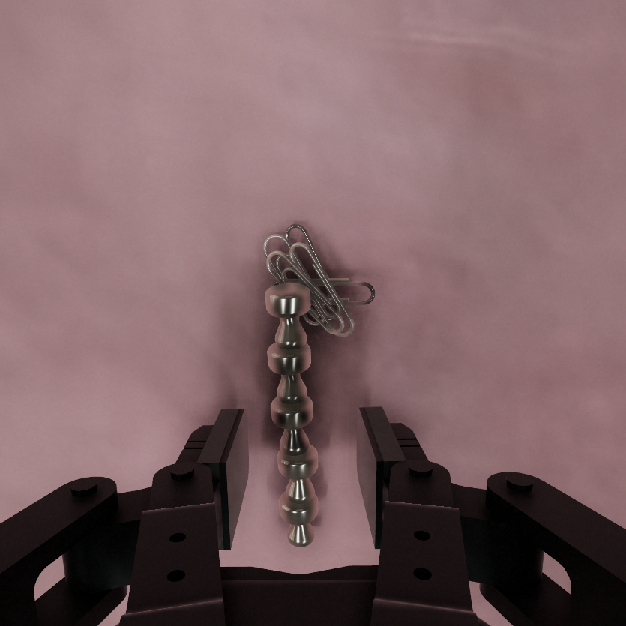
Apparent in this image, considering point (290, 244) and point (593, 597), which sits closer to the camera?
point (593, 597)

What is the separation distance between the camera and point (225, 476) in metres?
0.118

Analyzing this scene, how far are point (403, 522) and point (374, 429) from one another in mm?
51

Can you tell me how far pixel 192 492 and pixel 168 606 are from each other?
38 mm

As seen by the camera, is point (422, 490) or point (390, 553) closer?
point (390, 553)

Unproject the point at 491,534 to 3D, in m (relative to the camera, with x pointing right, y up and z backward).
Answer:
(0.034, -0.043, -0.103)

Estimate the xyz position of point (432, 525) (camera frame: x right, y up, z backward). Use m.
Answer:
(0.019, -0.033, -0.084)

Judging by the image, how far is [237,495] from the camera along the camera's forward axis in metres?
0.133

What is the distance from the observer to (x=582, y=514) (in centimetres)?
9.5

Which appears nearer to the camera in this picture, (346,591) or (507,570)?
(346,591)

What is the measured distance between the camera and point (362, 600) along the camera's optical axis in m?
0.076

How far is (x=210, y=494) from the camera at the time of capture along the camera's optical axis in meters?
0.102

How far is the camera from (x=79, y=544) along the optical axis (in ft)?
0.328

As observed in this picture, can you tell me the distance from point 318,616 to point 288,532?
3.81 inches

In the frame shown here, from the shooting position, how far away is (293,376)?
0.147 metres

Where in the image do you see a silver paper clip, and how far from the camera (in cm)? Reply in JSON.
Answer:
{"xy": [304, 277], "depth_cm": 14.5}

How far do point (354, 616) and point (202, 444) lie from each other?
0.073 m

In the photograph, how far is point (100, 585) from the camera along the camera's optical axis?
0.336ft
